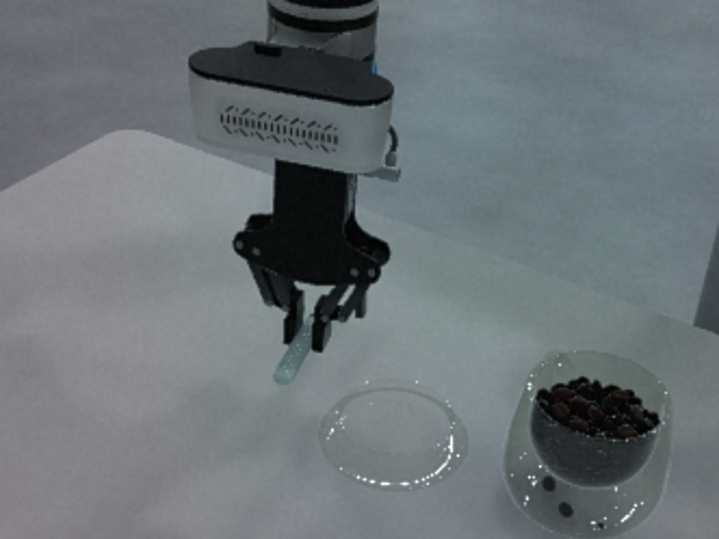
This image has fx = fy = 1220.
Does the surface at (x=31, y=156) or the clear glass dish near (x=390, y=449) sit farther from the camera? Of the pair the surface at (x=31, y=156) and the clear glass dish near (x=390, y=449), the one farther out is the surface at (x=31, y=156).
What depth would a depth sensor at the camera report for the spoon near (x=284, y=366)? Round it. The spoon near (x=284, y=366) is at a depth of 72 cm.
From the camera's viewpoint, is the surface at (x=5, y=475) closer in than the surface at (x=503, y=371)? Yes or no? Yes
Along the viewing direction, how far away is the surface at (x=414, y=520)? Round it. Seen from the camera, the surface at (x=414, y=520) lies at a depth of 70 cm.
Work out how far the surface at (x=501, y=488) is from the camera's viewpoint. Round it. The camera is separated from the surface at (x=501, y=488) by 72 cm.
Looking at this photo, is the surface at (x=254, y=412) farther from the camera than the surface at (x=700, y=239)? Yes or no? No
